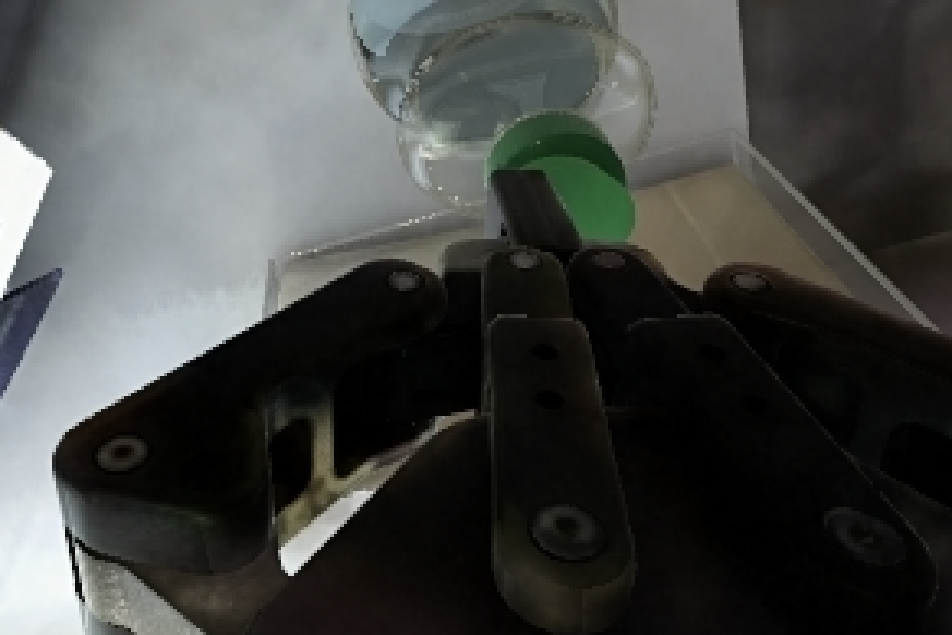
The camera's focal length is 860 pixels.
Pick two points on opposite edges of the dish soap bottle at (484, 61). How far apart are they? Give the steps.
Real size ≈ 7.6 cm
Edge pixels: (383, 108), (614, 1)
Apparent size = √((614 - 383)² + (108 - 1)²) = 255 px
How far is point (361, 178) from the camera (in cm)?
42.7
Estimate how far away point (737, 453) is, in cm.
8.4
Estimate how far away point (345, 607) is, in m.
0.074
